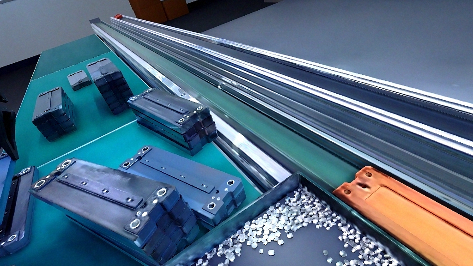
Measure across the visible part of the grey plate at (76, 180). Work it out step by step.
Actual size ≈ 5.8 cm
Opposite edges: (89, 223), (116, 169)
Size in pixels = sqrt((116 - 89)^2 + (223 - 169)^2) = 60 px
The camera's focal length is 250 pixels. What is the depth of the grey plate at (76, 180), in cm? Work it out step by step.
Depth = focal length * actual size / size in pixels = 250 * 5.8 / 60 = 24.2 cm
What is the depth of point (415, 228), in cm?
19.8
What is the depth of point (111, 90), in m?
0.495
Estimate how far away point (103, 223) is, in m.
0.201
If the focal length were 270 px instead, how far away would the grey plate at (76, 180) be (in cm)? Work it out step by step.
Depth = focal length * actual size / size in pixels = 270 * 5.8 / 60 = 26.1 cm
